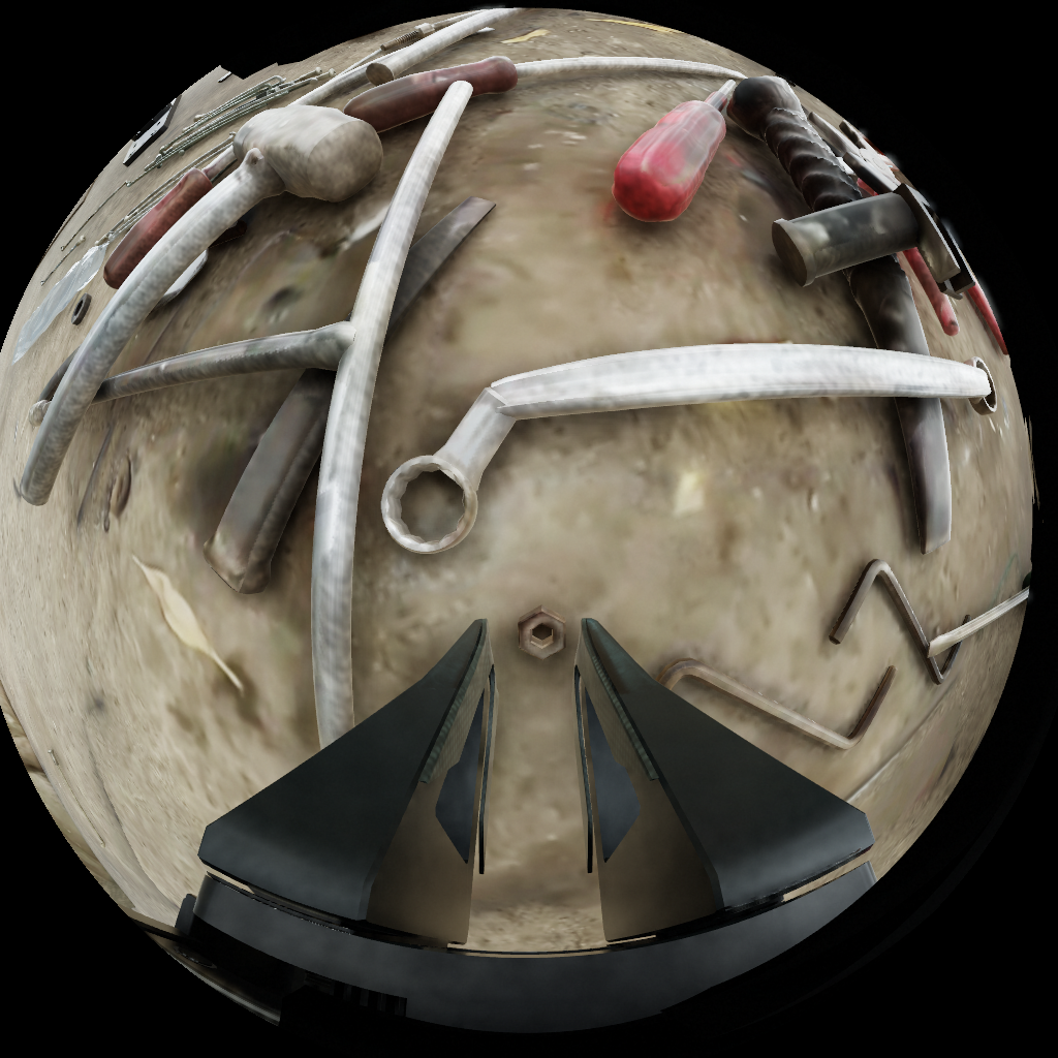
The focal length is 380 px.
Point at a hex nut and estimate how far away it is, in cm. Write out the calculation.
Location: (524, 642)
Endpoints: (541, 604), (541, 660)
Size in pixels = 660 - 604 = 56 px
Actual size ≈ 1.6 cm
Distance = focal length * actual size / size in pixels = 380 * 1.6 / 56 = 10.9 cm
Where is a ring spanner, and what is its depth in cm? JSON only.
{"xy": [813, 367], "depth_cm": 8.2}
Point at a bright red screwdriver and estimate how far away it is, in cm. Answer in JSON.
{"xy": [647, 167], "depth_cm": 7.7}
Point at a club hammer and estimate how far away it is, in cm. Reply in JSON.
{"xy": [328, 169], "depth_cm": 8.4}
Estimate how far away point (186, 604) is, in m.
0.11
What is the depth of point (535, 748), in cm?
10.9
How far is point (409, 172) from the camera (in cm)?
8.5
